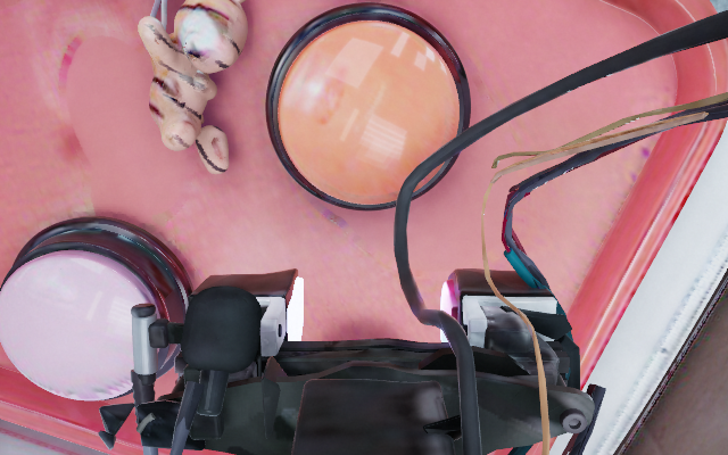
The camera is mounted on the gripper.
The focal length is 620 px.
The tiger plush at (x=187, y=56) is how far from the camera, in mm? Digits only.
239
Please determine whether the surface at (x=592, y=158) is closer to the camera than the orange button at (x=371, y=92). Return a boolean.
True
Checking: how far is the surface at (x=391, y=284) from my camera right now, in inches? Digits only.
11.7
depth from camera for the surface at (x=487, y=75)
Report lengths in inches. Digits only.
10.6
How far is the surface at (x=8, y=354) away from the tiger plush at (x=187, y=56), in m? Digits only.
0.154
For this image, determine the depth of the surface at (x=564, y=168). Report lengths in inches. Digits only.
5.7
